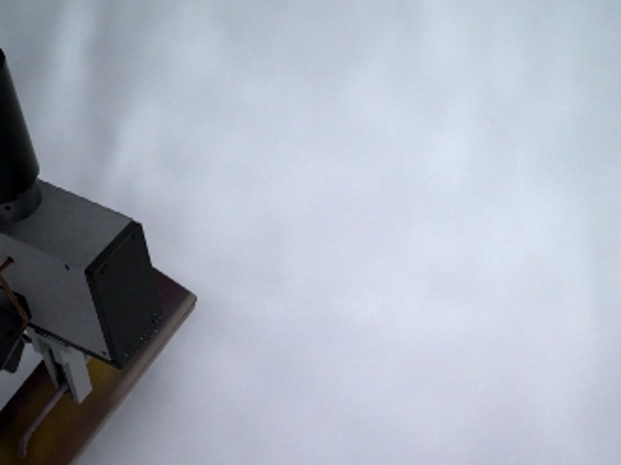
The additional distance from the camera to the point at <561, 72>, beyond the point at <468, 462>, is 173 mm.
From the look of it, the point at <301, 317> is 1045 mm from the camera.
Taking depth into account, the point at <272, 263> and the point at <561, 72> are 311 mm apart.
The depth at the point at <17, 314> is 828 mm.
